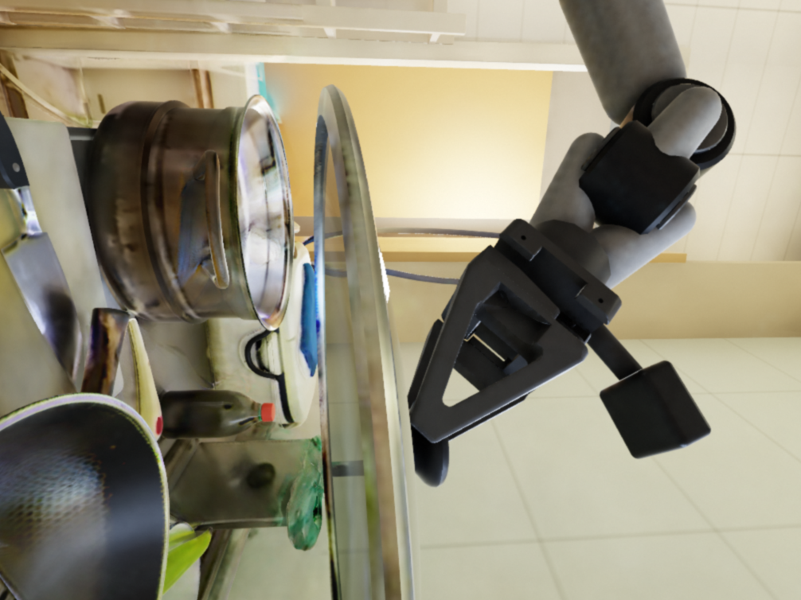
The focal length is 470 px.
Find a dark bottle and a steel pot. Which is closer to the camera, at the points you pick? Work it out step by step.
Dark bottle: at (208, 408), depth ≈ 61.3 cm
Steel pot: at (168, 228), depth ≈ 48.2 cm
Compare the depths: 48.2 < 61.3
Closer to the camera: steel pot
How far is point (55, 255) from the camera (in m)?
0.40
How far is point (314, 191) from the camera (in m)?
0.25
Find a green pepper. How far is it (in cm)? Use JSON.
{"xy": [189, 554], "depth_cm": 50.6}
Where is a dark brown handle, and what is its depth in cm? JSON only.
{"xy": [113, 329], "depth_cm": 42.9}
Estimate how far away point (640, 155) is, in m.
0.25
